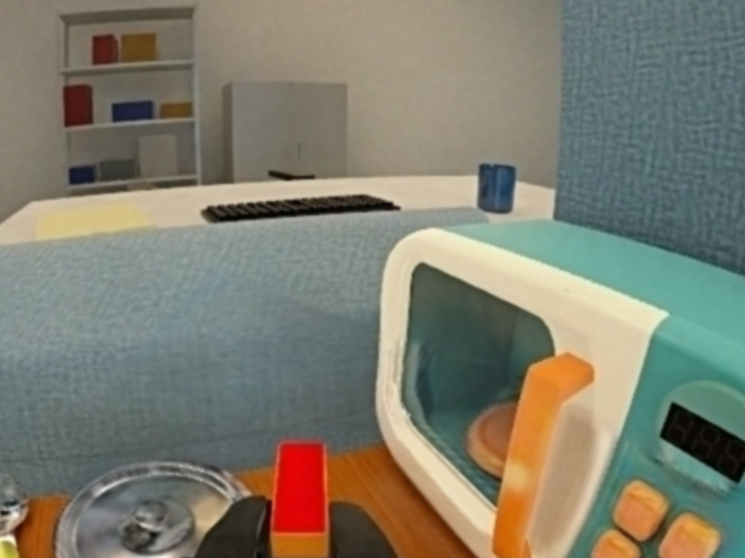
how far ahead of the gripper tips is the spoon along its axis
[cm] 6.8
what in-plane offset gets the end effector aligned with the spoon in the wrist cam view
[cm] left: 17.4 and down: 4.7
